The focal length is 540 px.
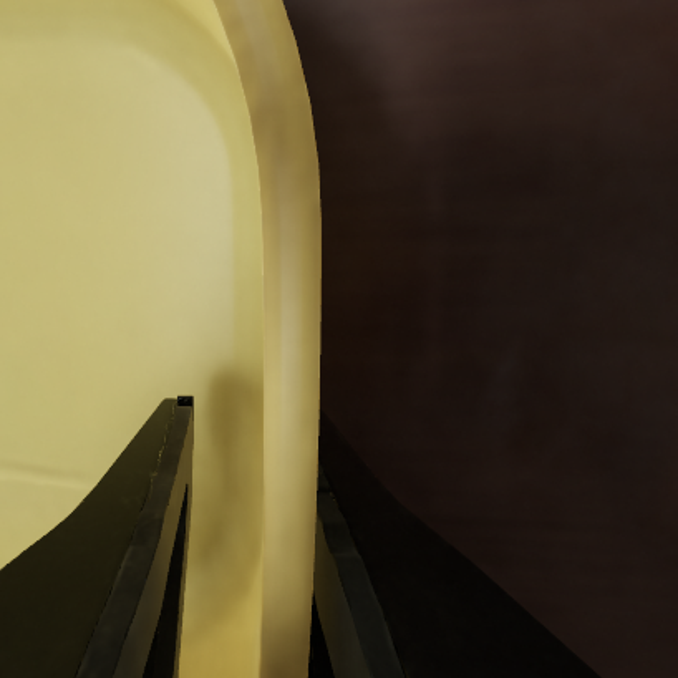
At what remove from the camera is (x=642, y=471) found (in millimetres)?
118

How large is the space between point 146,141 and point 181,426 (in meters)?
0.056

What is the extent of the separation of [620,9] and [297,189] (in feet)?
0.279

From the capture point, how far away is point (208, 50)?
0.292 feet

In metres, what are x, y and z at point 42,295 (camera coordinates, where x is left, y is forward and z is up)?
(0.065, 0.109, 0.010)

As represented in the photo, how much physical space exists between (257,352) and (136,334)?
0.027 meters

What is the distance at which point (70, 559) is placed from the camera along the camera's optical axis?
50mm

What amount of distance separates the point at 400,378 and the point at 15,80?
0.321ft

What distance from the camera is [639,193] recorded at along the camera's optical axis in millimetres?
102

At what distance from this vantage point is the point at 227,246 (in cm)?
10.4

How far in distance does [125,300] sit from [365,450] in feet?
0.195

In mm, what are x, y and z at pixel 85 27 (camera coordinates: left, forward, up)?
(49, 92, 59)

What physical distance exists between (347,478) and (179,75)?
0.254ft

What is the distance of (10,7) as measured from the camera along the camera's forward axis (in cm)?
8.9

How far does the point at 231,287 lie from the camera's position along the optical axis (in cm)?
10.7

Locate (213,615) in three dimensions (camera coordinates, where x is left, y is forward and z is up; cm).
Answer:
(2.9, 12.1, -5.9)

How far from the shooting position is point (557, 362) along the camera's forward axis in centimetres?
11.2

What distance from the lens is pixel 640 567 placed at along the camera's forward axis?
12.5 centimetres
